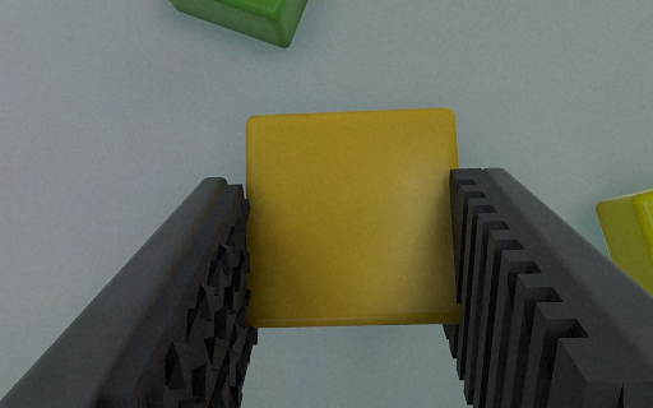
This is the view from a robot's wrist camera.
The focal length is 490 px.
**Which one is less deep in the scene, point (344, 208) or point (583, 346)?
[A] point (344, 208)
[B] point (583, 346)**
[B]

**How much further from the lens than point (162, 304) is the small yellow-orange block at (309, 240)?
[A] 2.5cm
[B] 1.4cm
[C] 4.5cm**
[A]

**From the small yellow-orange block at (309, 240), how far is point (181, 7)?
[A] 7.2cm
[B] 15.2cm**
[A]

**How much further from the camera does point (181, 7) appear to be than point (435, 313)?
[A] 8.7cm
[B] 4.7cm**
[B]

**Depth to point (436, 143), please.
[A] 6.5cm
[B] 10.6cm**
[A]

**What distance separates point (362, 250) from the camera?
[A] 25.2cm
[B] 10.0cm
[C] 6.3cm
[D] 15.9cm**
[C]

